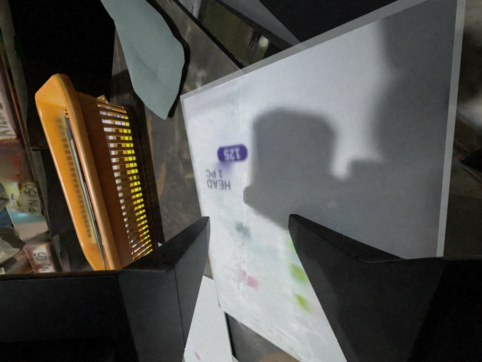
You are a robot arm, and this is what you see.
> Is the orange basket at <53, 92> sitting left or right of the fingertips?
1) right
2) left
2
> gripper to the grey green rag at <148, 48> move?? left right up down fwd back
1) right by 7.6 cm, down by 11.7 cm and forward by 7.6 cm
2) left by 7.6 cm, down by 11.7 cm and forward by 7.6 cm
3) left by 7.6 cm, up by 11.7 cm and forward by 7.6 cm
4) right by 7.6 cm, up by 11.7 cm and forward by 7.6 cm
3
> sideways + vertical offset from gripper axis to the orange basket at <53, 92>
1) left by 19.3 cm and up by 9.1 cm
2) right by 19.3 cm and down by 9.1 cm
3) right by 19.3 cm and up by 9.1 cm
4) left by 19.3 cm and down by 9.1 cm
1
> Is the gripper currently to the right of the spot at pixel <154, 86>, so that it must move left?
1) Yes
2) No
1
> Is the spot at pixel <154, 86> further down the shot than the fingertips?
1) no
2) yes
1
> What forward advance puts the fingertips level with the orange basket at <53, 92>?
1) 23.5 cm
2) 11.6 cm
2
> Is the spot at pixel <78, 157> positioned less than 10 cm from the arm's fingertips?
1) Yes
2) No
2
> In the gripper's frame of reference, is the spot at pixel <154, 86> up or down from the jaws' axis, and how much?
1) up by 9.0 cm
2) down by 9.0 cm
1
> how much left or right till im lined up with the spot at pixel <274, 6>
Right by 1.6 cm
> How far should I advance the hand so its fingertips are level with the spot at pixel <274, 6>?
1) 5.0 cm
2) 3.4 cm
2
